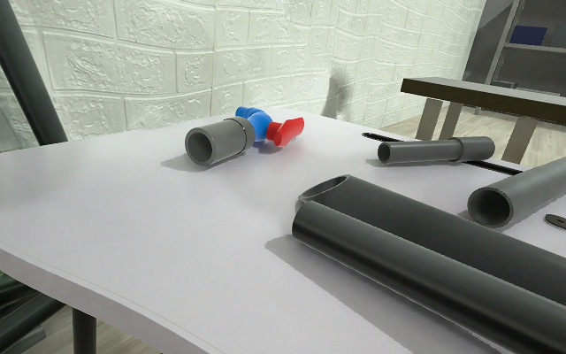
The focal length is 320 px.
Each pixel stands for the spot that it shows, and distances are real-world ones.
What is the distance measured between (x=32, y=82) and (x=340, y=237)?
1.308 feet

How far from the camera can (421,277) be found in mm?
125

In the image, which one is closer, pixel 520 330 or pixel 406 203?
pixel 520 330

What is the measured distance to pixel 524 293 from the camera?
0.367ft

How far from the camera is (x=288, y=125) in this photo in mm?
309

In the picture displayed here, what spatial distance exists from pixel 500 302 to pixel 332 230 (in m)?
0.068

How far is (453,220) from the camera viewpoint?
0.159 metres

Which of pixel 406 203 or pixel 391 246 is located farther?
pixel 406 203

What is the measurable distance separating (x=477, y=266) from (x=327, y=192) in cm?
8.3

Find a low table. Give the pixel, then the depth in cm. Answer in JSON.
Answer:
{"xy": [494, 96], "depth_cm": 92.1}

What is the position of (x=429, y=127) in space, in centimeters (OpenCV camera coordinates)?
(48.0, -16.1, 105.8)

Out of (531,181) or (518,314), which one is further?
(531,181)

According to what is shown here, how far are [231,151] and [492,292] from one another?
197 mm

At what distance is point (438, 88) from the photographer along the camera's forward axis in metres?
1.005

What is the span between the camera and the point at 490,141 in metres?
0.350

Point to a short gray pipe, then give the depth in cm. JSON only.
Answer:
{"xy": [426, 150], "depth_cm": 31.7}

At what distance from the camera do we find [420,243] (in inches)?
6.36

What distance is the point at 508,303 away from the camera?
11.0 cm

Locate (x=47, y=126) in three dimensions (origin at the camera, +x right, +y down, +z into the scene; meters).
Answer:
(-0.285, -0.061, 0.390)
